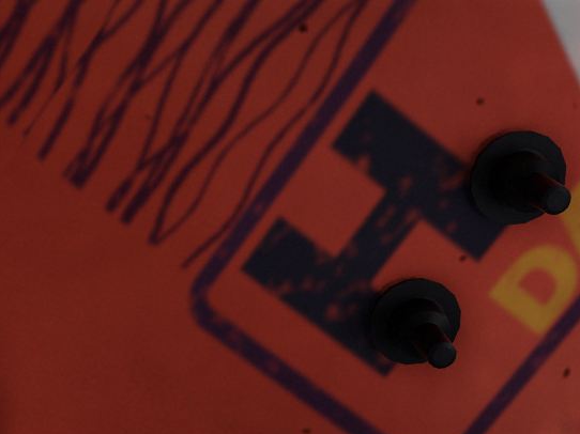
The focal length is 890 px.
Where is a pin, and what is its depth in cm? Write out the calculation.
Pixel: (506, 197)
Edge pixels: (469, 185), (566, 169)
Apparent size = sqrt((566 - 469)^2 + (185 - 169)^2) = 98 px
True size ≈ 1.4 cm
Depth = focal length * true size / apparent size = 890 * 1.4 / 98 = 12.7 cm
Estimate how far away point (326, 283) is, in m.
0.135
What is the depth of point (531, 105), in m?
0.129
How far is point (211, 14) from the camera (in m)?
0.121
